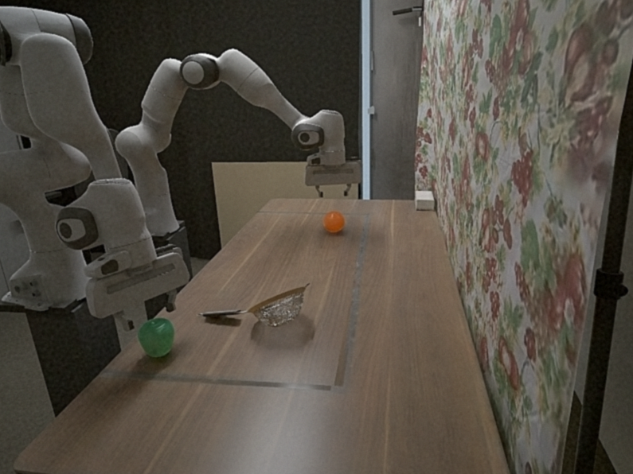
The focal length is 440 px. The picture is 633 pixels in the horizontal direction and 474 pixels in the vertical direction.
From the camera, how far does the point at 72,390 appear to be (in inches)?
47.67

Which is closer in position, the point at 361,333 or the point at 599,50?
the point at 599,50

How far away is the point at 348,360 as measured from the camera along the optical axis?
87.9 centimetres

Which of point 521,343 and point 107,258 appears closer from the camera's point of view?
point 521,343

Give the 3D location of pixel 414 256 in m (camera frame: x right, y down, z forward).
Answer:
(0.304, 0.060, 1.344)

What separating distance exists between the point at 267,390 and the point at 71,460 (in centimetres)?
31.7

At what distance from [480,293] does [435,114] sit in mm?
853

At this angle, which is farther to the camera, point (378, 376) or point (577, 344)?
point (378, 376)

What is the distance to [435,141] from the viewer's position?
160.6 centimetres

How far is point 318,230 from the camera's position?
1.601 meters

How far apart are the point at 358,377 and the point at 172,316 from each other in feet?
1.620

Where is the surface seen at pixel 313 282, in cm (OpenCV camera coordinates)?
(-0.8, 12.5, 120.6)

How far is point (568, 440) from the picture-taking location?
1.752 m

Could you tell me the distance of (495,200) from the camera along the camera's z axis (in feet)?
2.639

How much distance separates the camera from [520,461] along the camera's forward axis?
66.4cm

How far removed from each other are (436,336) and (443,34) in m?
0.938

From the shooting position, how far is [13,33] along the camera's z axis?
801 mm
